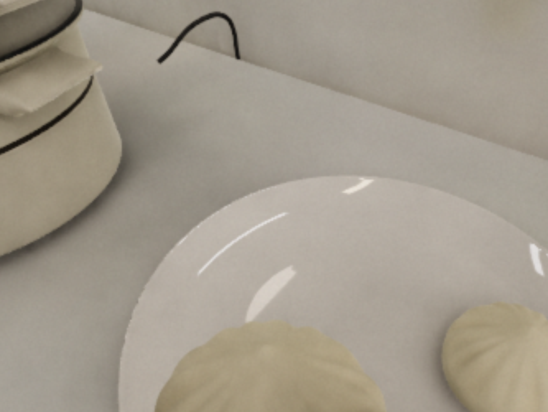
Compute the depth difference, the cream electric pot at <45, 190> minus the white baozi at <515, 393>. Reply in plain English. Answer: The depth of the cream electric pot at <45, 190> exceeds that of the white baozi at <515, 393> by 13.8 cm.
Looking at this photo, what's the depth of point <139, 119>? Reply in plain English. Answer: Along the camera's viewing axis, point <139, 119> is 52.1 cm out.
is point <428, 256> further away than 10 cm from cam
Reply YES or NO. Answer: YES
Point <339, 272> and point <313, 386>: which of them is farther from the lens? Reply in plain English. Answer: Of the two, point <339, 272> and point <313, 386>, the farther is point <339, 272>.
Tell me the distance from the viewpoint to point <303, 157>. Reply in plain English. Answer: The camera sees point <303, 157> at a depth of 45.1 cm.
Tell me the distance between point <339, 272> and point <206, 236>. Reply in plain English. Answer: Measured point to point, point <339, 272> and point <206, 236> are 11.1 cm apart.
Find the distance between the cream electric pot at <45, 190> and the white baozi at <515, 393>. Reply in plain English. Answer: Between the cream electric pot at <45, 190> and the white baozi at <515, 393>, the distance is 36.9 cm.
